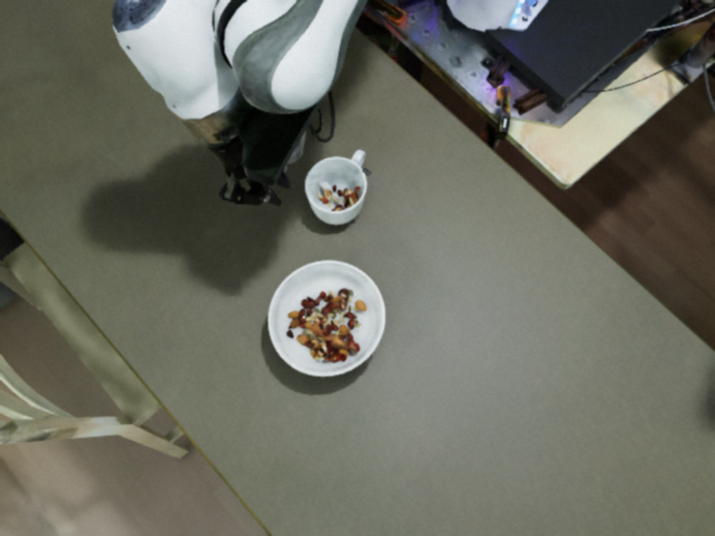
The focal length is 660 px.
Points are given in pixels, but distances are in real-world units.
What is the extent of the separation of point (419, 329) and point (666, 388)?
365mm

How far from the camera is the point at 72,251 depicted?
1018 millimetres

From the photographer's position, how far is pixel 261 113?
736 millimetres

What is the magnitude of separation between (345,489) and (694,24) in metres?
1.035

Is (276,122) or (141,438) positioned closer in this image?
(276,122)

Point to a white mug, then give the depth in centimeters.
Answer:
(342,172), 101.7 centimeters

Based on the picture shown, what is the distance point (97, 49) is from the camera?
3.701ft

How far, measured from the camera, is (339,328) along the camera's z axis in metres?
0.962

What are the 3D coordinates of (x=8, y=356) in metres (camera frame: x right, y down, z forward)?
(-1.001, 0.255, 1.890)

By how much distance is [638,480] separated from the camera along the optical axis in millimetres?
916

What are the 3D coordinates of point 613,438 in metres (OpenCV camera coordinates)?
(0.363, 0.241, 0.933)

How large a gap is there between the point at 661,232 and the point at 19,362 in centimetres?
192.5

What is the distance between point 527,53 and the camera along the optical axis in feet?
3.705

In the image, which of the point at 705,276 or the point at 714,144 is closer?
the point at 705,276

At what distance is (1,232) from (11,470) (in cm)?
65.8

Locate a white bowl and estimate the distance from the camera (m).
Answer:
(332, 273), 0.963 m

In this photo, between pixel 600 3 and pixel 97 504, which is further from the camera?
pixel 97 504

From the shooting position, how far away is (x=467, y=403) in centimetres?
94.8

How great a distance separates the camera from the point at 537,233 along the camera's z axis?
102.6 cm
